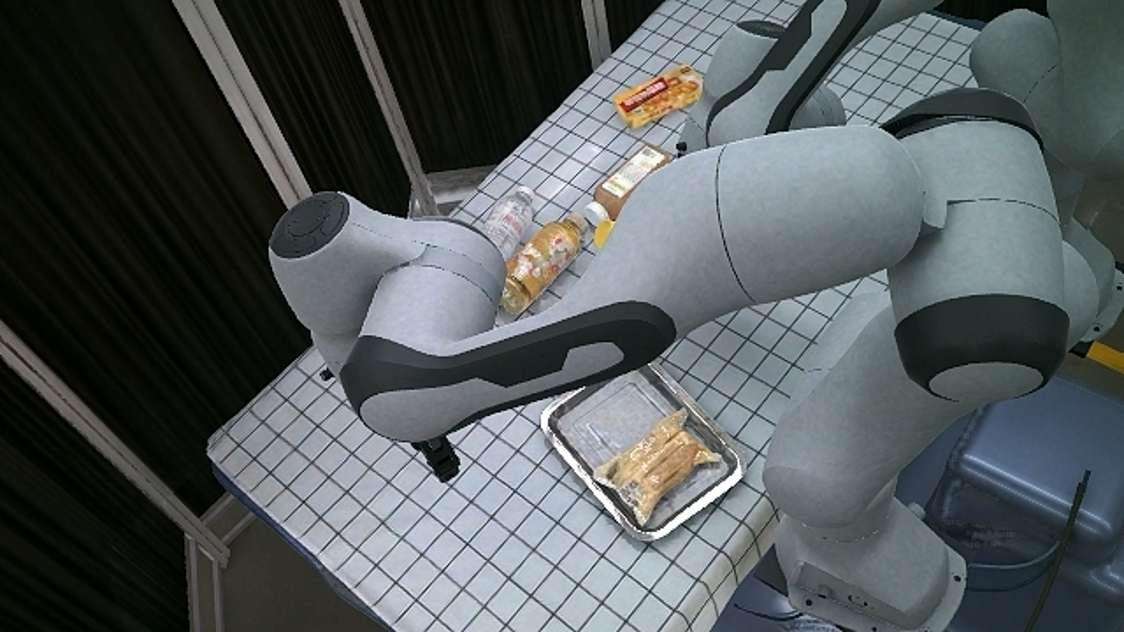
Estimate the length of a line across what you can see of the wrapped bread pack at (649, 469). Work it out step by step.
Physical size ~ 12.3 cm
Opposite edges: (620, 495), (691, 435)
Size in the image = sqrt((691 - 620)**2 + (495 - 435)**2) = 93 px
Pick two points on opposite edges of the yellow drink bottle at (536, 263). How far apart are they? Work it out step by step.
Physical size ~ 6.7 cm
Opposite edges: (521, 248), (553, 279)
Size in the image = sqrt((553 - 521)**2 + (279 - 248)**2) = 45 px
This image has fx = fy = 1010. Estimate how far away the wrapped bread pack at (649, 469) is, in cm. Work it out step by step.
Distance = focal length * physical size / size in the image = 1010 * 12.3 / 93 = 133.6 cm
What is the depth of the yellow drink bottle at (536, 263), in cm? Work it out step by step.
Distance = focal length * physical size / size in the image = 1010 * 6.7 / 45 = 150.4 cm
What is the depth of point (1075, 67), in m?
1.079
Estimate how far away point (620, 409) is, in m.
1.401
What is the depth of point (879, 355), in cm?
83.3
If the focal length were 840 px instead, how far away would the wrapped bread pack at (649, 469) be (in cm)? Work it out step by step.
Distance = focal length * physical size / size in the image = 840 * 12.3 / 93 = 111.1 cm
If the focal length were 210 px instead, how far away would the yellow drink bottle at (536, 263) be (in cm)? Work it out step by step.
Distance = focal length * physical size / size in the image = 210 * 6.7 / 45 = 31.3 cm
